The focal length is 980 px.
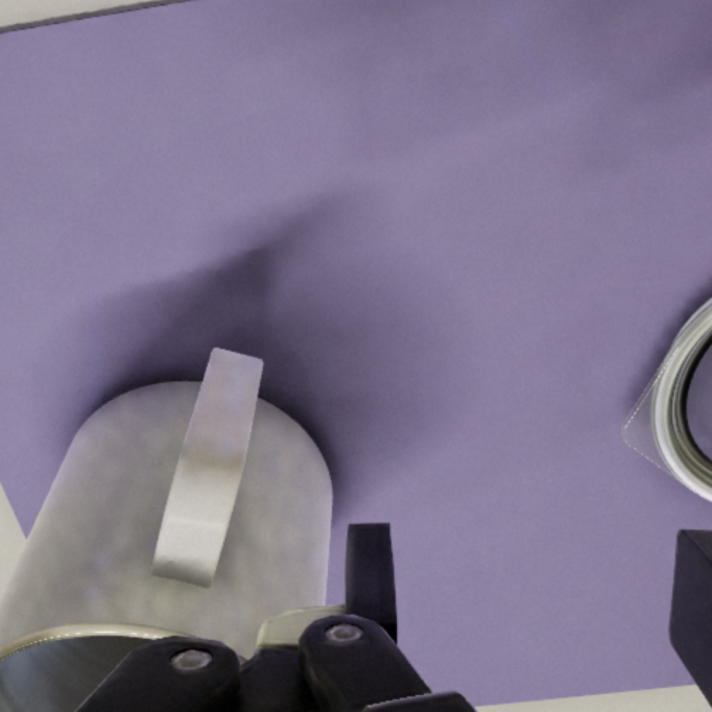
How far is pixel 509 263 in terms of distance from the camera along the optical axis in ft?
0.882

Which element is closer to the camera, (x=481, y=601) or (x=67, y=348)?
(x=67, y=348)

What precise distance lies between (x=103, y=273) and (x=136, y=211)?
22 mm

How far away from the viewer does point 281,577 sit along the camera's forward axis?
0.240 metres

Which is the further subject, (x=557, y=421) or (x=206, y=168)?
(x=557, y=421)

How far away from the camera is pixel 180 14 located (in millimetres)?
237

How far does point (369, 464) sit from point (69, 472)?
90 mm

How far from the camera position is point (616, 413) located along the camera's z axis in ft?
0.962

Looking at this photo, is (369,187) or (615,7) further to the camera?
(369,187)

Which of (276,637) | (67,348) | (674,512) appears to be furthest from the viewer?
(674,512)

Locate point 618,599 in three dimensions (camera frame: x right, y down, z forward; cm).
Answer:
(9.0, 8.4, 33.3)

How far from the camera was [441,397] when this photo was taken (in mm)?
292

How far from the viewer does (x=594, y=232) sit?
263 millimetres

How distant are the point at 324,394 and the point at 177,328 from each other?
0.155 feet

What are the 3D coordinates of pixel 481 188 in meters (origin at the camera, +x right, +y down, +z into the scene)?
(0.033, -0.044, 0.258)

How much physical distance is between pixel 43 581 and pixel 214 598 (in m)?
0.040

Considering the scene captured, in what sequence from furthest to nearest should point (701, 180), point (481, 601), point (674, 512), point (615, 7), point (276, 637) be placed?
point (481, 601) > point (674, 512) > point (701, 180) > point (615, 7) > point (276, 637)

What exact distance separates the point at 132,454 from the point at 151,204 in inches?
2.62

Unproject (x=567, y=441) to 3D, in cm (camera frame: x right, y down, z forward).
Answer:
(6.5, 2.6, 29.9)

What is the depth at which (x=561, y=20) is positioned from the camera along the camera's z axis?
235 mm

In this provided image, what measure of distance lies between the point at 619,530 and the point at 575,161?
0.129m

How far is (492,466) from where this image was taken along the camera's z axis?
1.000ft

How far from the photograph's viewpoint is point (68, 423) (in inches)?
11.82
